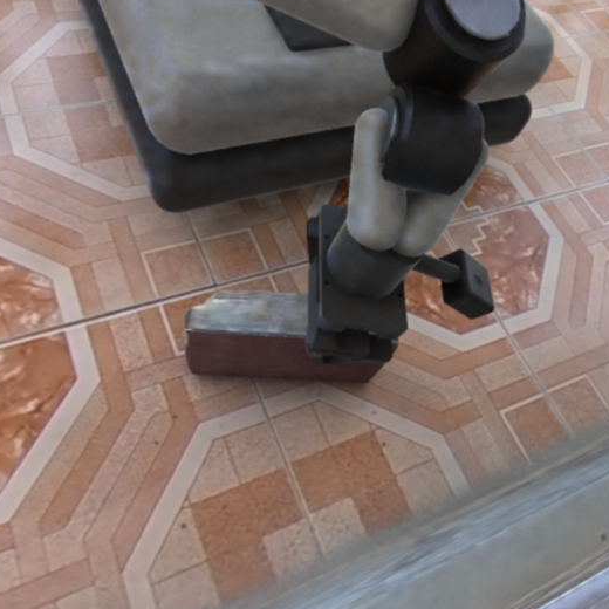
Estimate how far from the lens pixel [527, 405] is. (Unit: millimeters) Leave out the unit. 571
Estimate how far from the lens pixel [454, 199] is. (Unit: millimeters) Leave out the unit. 331
Estimate how far from the lens pixel [207, 341] is. (Unit: millimeters) Leave out the unit. 455
Estimate how far from the lens pixel [8, 512] is. (Unit: millimeters) Leave out the unit. 435
Estimate how far from the lens pixel [154, 402] is. (Unit: millimeters) Leave out the unit. 502
